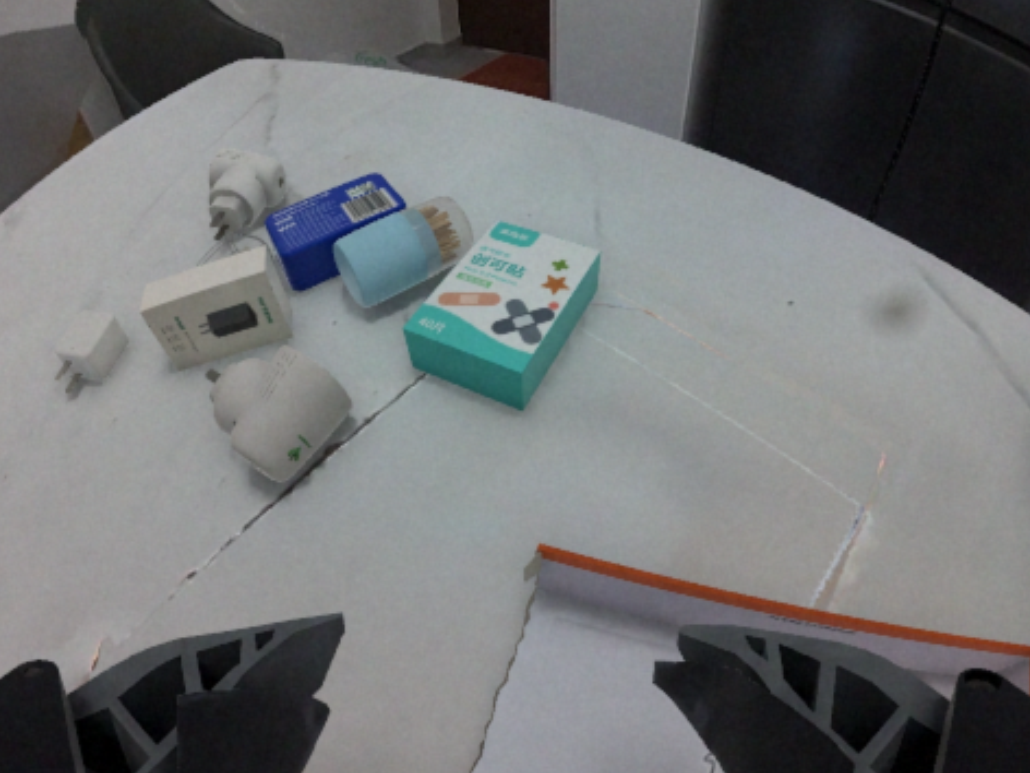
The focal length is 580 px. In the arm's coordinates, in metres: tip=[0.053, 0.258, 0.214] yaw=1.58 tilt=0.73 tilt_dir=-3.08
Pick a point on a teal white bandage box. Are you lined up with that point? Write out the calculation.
Teal white bandage box: at (518, 319)
Going straight down, the gripper lands at: (520, 714)
Gap right in the picture ~ 0.001 m
Gap up in the picture ~ 0.178 m
Picture right, in the arm's axes = (cos(yaw), sin(yaw)) = (cos(1.58), sin(1.58)) = (-0.009, 1.000)
Picture up, in the arm's axes = (-sin(yaw), cos(yaw)) = (-1.000, -0.009)
Move = gap right * picture right + gap up * picture up = 0.001 * (-0.009, 1.000) + 0.178 * (-1.000, -0.009) = (-0.178, -0.001) m
New position = tip + move = (0.053, 0.258) + (-0.178, -0.001) = (-0.125, 0.257) m
Distance to move = sqrt((-0.178)**2 + (-0.001)**2) = 0.178 m
Lined up (within 0.02 m)? 0.178 >= 0.02, so no
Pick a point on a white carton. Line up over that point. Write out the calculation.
White carton: at (221, 304)
Going straight down, the gripper lands at: (520, 714)
Gap right in the picture ~ -0.161 m
Gap up in the picture ~ 0.191 m
Picture right, in the arm's axes = (cos(yaw), sin(yaw)) = (cos(1.58), sin(1.58)) = (-0.009, 1.000)
Picture up, in the arm's axes = (-sin(yaw), cos(yaw)) = (-1.000, -0.009)
Move = gap right * picture right + gap up * picture up = -0.161 * (-0.009, 1.000) + 0.191 * (-1.000, -0.009) = (-0.190, -0.163) m
New position = tip + move = (0.053, 0.258) + (-0.190, -0.163) = (-0.137, 0.095) m
Distance to move = sqrt((-0.190)**2 + (-0.163)**2) = 0.250 m
Already lined up (within 0.02 m)? 0.250 >= 0.02, so no
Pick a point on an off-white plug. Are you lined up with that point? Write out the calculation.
Off-white plug: at (293, 396)
Going straight down, the gripper lands at: (520, 714)
Gap right in the picture ~ -0.098 m
Gap up in the picture ~ 0.124 m
Picture right, in the arm's axes = (cos(yaw), sin(yaw)) = (cos(1.58), sin(1.58)) = (-0.009, 1.000)
Picture up, in the arm's axes = (-sin(yaw), cos(yaw)) = (-1.000, -0.009)
Move = gap right * picture right + gap up * picture up = -0.098 * (-0.009, 1.000) + 0.124 * (-1.000, -0.009) = (-0.123, -0.099) m
New position = tip + move = (0.053, 0.258) + (-0.123, -0.099) = (-0.070, 0.159) m
Distance to move = sqrt((-0.123)**2 + (-0.099)**2) = 0.158 m
Lined up (within 0.02 m)? 0.158 >= 0.02, so no
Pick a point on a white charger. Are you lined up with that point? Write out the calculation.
White charger: at (84, 346)
Going straight down, the gripper lands at: (520, 714)
Gap right in the picture ~ -0.271 m
Gap up in the picture ~ 0.182 m
Picture right, in the arm's axes = (cos(yaw), sin(yaw)) = (cos(1.58), sin(1.58)) = (-0.009, 1.000)
Picture up, in the arm's axes = (-sin(yaw), cos(yaw)) = (-1.000, -0.009)
Move = gap right * picture right + gap up * picture up = -0.271 * (-0.009, 1.000) + 0.182 * (-1.000, -0.009) = (-0.180, -0.273) m
New position = tip + move = (0.053, 0.258) + (-0.180, -0.273) = (-0.127, -0.015) m
Distance to move = sqrt((-0.180)**2 + (-0.273)**2) = 0.327 m
Lined up (within 0.02 m)? 0.327 >= 0.02, so no
